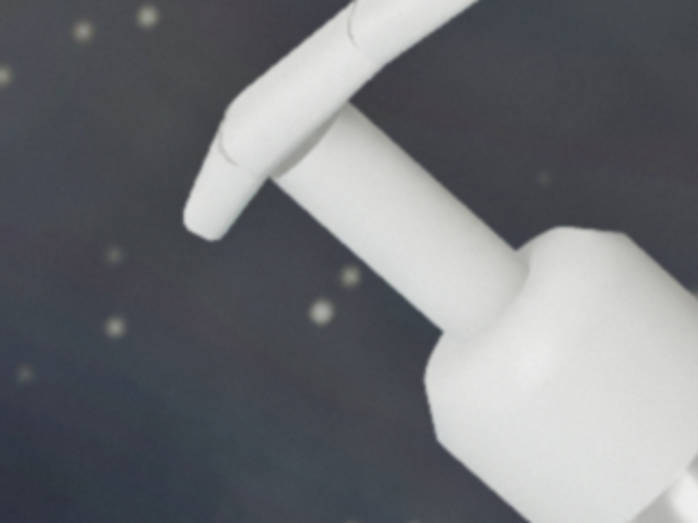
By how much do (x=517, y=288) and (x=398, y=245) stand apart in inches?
0.57

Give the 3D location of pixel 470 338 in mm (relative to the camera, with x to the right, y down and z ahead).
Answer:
(13, 8, 449)

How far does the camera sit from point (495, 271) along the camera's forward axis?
0.446m

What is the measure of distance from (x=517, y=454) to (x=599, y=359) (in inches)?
0.56

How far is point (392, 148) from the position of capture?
445 millimetres

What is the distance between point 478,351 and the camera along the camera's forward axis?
1.463 feet

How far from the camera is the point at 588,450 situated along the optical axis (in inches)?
17.41

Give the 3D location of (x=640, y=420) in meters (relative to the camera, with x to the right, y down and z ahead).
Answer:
(0.031, 0.017, 0.442)

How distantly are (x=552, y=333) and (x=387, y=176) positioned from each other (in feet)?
0.081

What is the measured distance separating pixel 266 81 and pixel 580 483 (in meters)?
0.055

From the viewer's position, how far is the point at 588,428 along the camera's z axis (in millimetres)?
441

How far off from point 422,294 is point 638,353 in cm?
2.5

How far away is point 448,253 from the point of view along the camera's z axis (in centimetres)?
44.4

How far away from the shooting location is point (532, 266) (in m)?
0.450

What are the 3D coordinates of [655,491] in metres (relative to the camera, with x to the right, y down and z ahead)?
(0.033, 0.025, 0.444)

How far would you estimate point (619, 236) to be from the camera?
1.484 ft

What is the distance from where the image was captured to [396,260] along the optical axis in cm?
44.5
